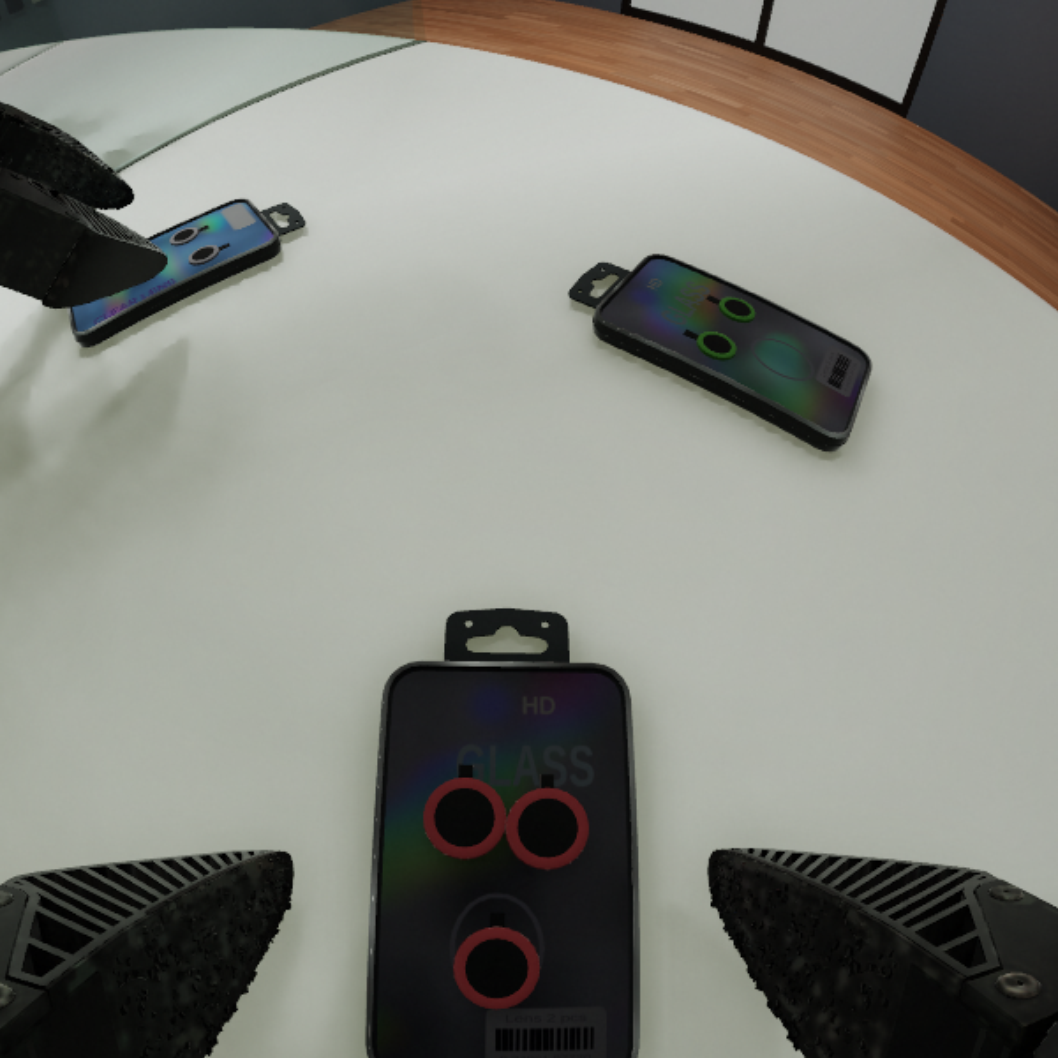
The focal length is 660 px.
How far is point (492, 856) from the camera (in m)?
0.128
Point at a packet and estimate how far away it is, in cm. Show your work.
Pixel: (487, 766)
Edges: (372, 849), (637, 849)
Apparent size = 637 − 372 = 265 px
Actual size ≈ 5.5 cm
Distance from the camera = focal length × actual size / apparent size = 660 × 5.5 / 265 = 13.7 cm
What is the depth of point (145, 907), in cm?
7.1
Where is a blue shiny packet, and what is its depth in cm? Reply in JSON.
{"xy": [205, 244], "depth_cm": 22.3}
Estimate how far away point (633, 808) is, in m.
0.130
